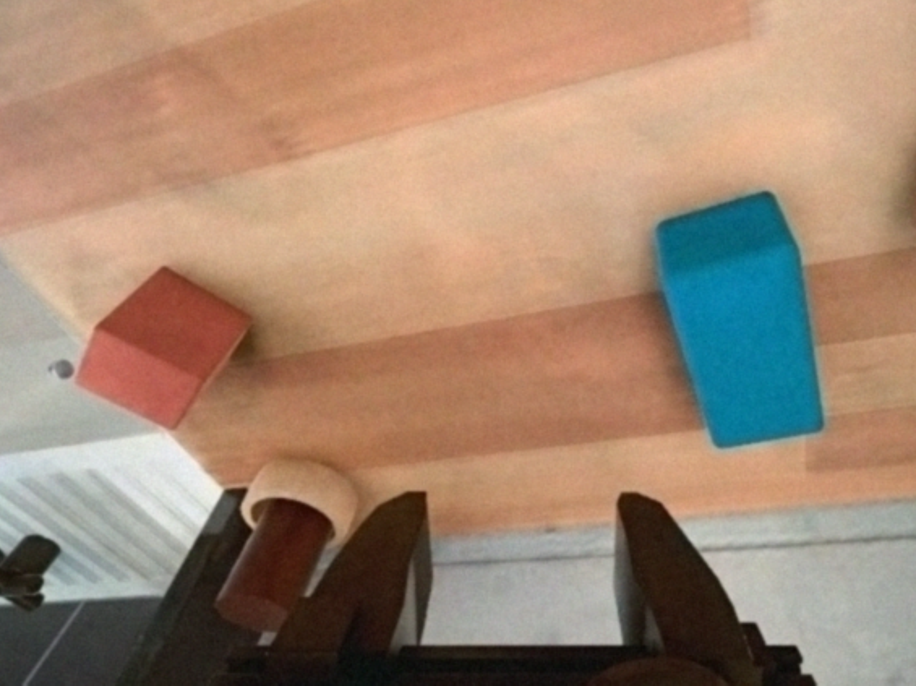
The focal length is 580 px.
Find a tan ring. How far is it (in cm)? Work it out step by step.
Location: (282, 480)
Opposite edges: (249, 486), (353, 514)
Size in the image = √((353 - 249)² + (514 - 486)²) = 108 px
Physical size ≈ 4.0 cm
Distance = focal length × physical size / size in the image = 580 × 4.0 / 108 = 21.5 cm
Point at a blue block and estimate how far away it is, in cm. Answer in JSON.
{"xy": [740, 318], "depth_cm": 13.3}
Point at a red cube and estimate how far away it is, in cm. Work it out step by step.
Location: (172, 325)
Opposite edges: (124, 408), (197, 283)
Size in the image = √((197 - 124)² + (408 - 283)²) = 145 px
Physical size ≈ 4.1 cm
Distance = focal length × physical size / size in the image = 580 × 4.1 / 145 = 16.4 cm
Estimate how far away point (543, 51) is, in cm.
12.8
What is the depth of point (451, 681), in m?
0.096
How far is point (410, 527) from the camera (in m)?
0.123
